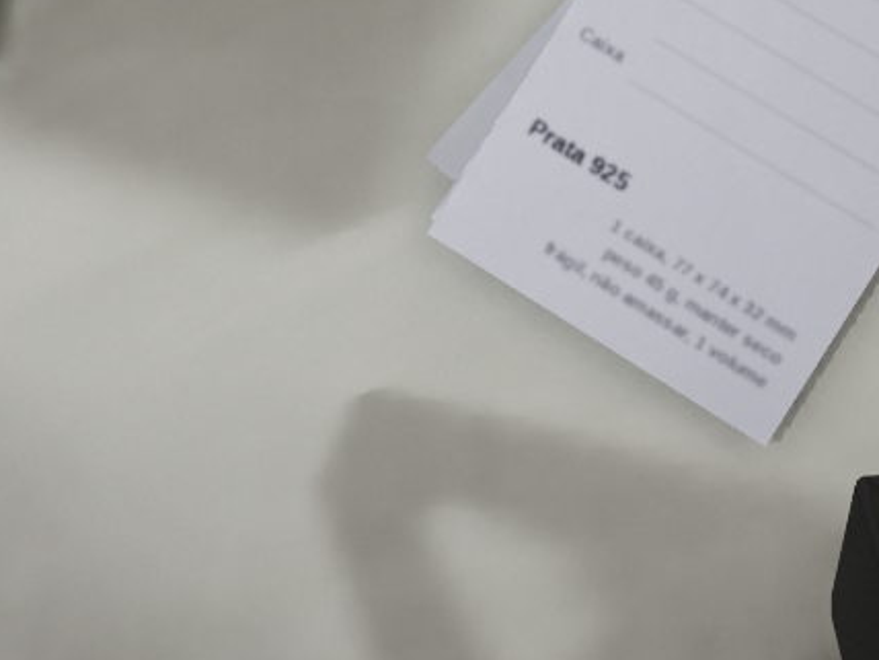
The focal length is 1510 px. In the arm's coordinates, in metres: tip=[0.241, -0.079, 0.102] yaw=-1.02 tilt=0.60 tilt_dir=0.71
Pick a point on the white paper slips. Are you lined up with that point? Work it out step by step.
White paper slips: at (767, 198)
Spot straight below the gripper: (349, 463)
Gap right in the image ≈ 0.050 m
Gap up in the image ≈ 0.032 m
Image right, in the arm's axes = (cos(yaw), sin(yaw)) = (cos(-1.02), sin(-1.02)) = (0.523, -0.852)
Image up, in the arm's axes = (-sin(yaw), cos(yaw)) = (0.852, 0.523)
Move = gap right × image right + gap up × image up = 0.050 × (0.523, -0.852) + 0.032 × (0.852, 0.523) = (0.053, -0.026) m
Goal = tip + move = (0.241, -0.079) + (0.053, -0.026) = (0.294, -0.105) m
Length of the move = √(0.053² + (-0.026)²) = 0.059 m
Lined up (within 0.02 m)? 0.059 ≥ 0.02, so no
